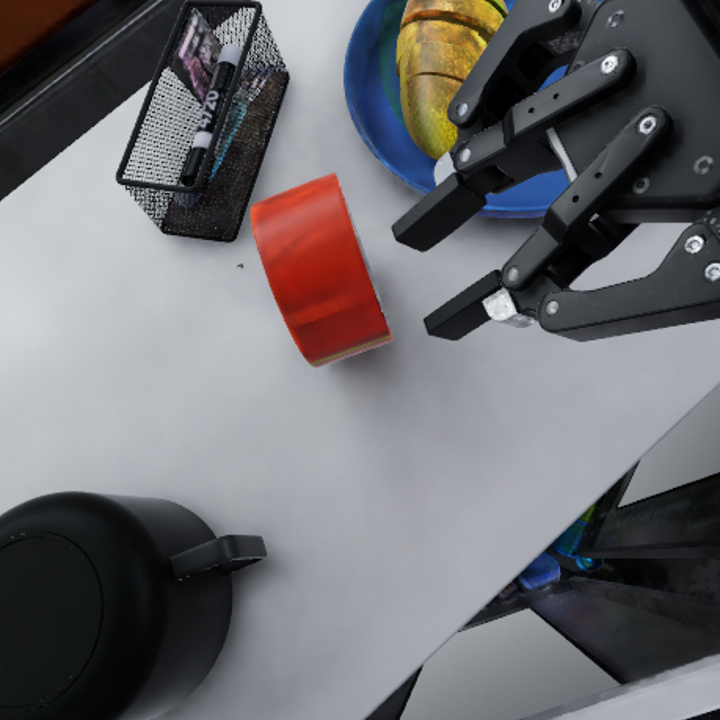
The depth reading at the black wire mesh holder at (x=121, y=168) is 36.9 cm.
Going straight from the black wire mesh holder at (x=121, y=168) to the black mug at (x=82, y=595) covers 25.7 cm.
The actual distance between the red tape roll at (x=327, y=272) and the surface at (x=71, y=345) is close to 22.9 cm.
